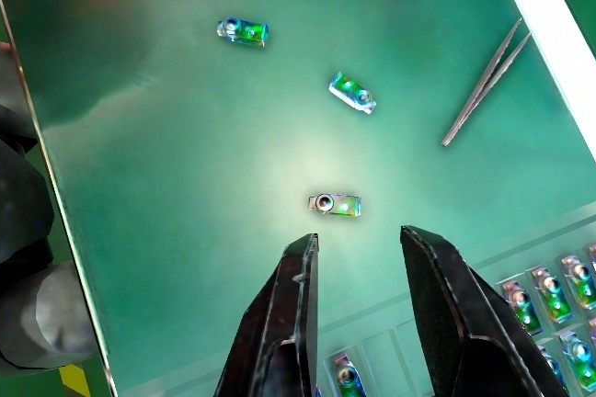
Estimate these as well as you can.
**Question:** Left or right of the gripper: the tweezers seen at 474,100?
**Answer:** right

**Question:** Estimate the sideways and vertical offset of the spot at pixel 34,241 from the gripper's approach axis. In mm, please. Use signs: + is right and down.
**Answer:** [-275, 104]

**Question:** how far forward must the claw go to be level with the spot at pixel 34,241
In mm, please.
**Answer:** 133

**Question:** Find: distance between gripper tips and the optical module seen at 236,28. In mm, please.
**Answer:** 173

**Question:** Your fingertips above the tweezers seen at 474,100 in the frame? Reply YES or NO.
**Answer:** NO.

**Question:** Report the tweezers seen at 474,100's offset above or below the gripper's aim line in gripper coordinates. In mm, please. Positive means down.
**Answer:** -20

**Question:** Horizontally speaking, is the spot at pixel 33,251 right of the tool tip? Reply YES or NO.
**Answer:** NO.

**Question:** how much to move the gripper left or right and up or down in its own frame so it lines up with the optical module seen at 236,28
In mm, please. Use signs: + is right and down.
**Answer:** [-72, -64]

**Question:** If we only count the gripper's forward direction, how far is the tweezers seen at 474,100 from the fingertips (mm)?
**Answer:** 134

